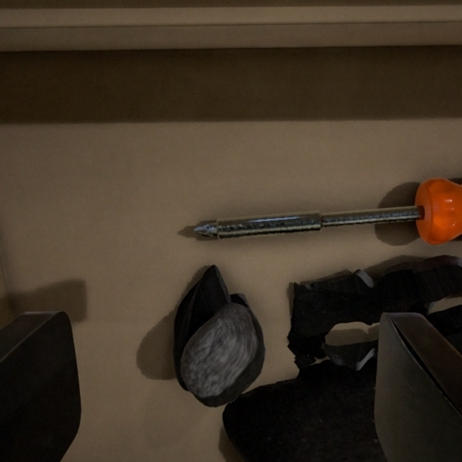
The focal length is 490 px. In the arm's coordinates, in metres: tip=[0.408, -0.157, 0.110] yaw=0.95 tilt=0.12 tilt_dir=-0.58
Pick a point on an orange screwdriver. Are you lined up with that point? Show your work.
Orange screwdriver: pixel (435, 214)
Going straight down, the gripper lands at: (248, 184)
Gap right in the picture ≈ 0.080 m
Gap up in the picture ≈ -0.007 m
Picture right, in the arm's axes = (cos(yaw), sin(yaw)) = (cos(0.95), sin(0.95)) = (0.582, 0.813)
Picture up, in the arm's axes = (-sin(yaw), cos(yaw)) = (-0.813, 0.582)
Move = gap right × picture right + gap up × picture up = 0.080 × (0.582, 0.813) + (-0.007) × (-0.813, 0.582) = (0.052, 0.061) m
Goal = tip + move = (0.408, -0.157) + (0.052, 0.061) = (0.460, -0.096) m
Distance to move = √(0.052² + 0.061²) = 0.080 m
Lined up (within 0.02 m)? 0.080 ≥ 0.02, so no
